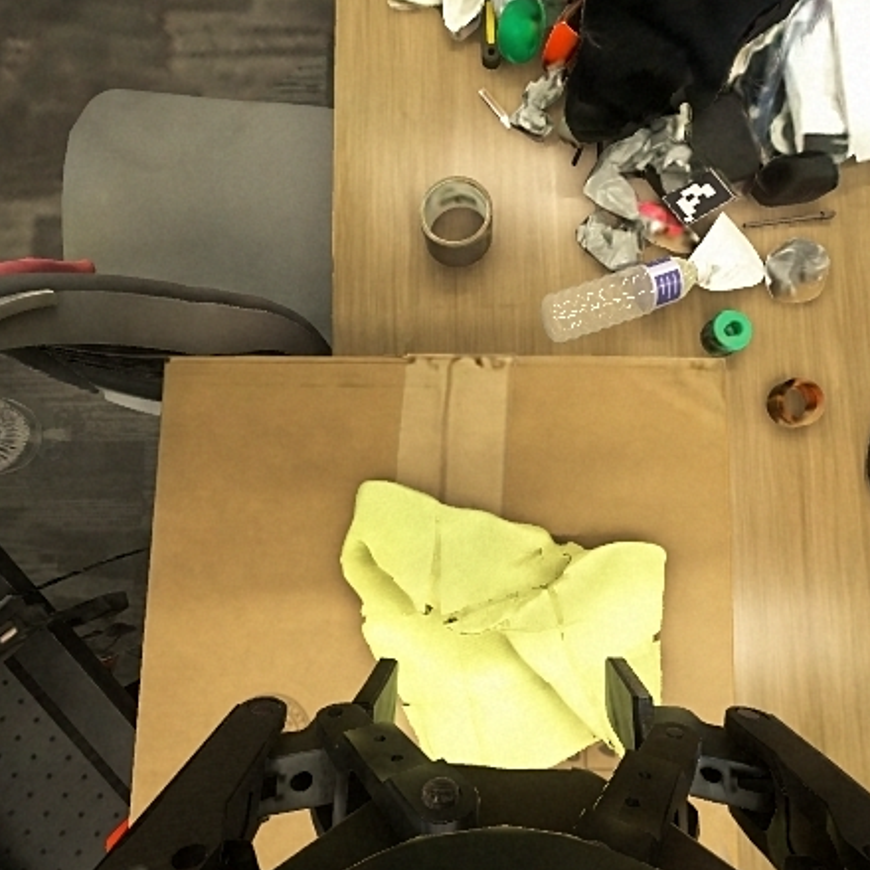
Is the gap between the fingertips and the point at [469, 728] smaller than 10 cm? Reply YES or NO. YES
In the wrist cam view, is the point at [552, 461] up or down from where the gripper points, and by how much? up 8.9 cm
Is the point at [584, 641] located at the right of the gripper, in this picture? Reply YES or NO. YES
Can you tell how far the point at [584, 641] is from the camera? 24.0 cm
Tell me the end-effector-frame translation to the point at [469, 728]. left 1.7 cm; down 5.5 cm; forward 6.5 cm
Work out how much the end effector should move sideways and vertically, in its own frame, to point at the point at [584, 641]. right 4.6 cm; down 1.1 cm
